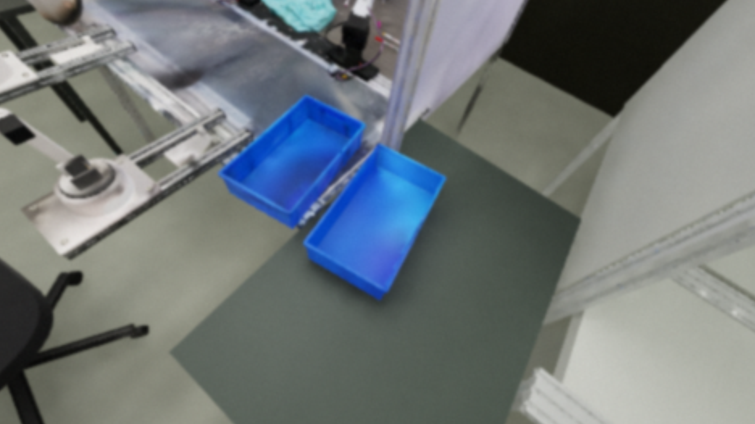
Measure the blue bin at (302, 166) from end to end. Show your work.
True size ≈ 33.9 cm
Endpoints: (252, 206), (332, 107)
Size in pixels = √((332 − 252)² + (206 − 107)²) = 127 px
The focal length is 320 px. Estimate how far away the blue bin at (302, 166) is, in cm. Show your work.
Distance = focal length × true size ÷ size in pixels = 320 × 33.9 ÷ 127 = 85.4 cm
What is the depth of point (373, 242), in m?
0.765
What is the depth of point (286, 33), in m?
1.204
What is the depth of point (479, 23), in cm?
103.4
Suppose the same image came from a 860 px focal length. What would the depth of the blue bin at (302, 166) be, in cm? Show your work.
Distance = focal length × true size ÷ size in pixels = 860 × 33.9 ÷ 127 = 229.6 cm
